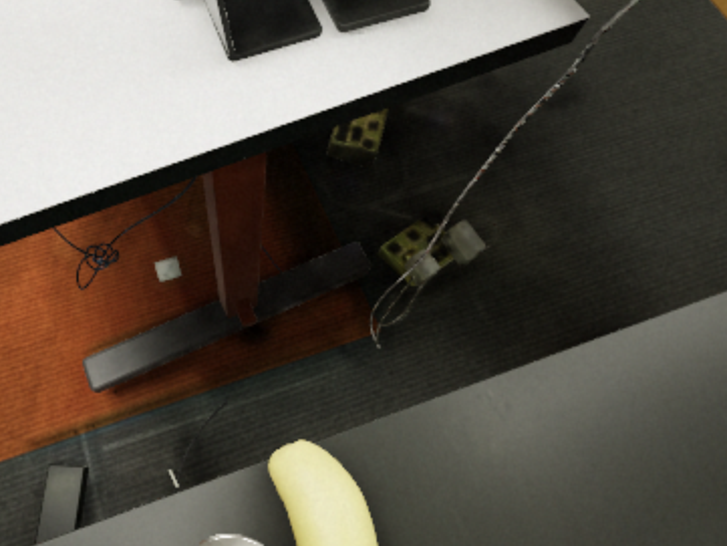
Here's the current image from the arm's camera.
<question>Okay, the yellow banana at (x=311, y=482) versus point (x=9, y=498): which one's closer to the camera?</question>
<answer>Going with the yellow banana at (x=311, y=482).</answer>
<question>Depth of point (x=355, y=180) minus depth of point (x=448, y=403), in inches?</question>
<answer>About 38.3 inches further away.</answer>
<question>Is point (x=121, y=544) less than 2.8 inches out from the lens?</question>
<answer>no</answer>
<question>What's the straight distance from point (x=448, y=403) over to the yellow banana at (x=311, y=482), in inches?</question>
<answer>Roughly 3.2 inches.</answer>
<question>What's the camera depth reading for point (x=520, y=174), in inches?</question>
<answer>Roughly 51.6 inches.</answer>
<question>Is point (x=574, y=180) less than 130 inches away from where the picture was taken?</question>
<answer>yes</answer>
